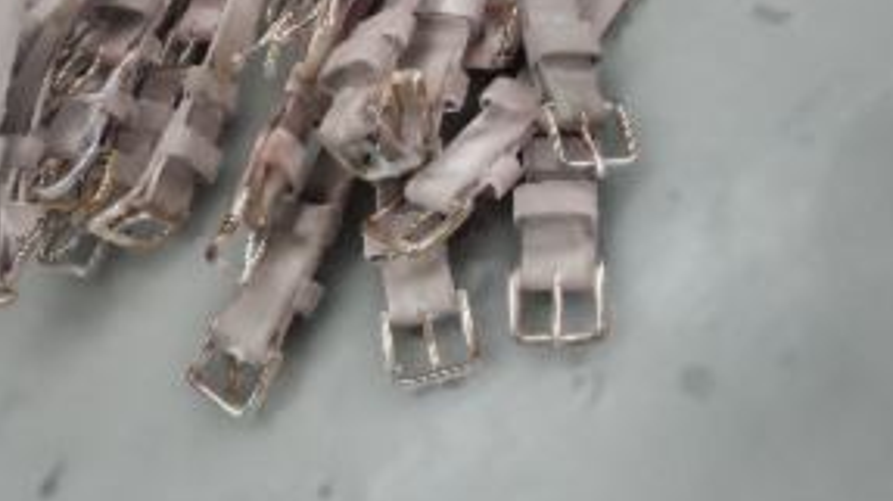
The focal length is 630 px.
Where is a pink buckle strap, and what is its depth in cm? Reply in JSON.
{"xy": [505, 126], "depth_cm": 18.3}
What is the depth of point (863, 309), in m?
0.155
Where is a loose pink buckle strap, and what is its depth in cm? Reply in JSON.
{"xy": [213, 85], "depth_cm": 21.8}
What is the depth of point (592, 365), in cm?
16.8
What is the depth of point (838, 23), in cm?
18.4
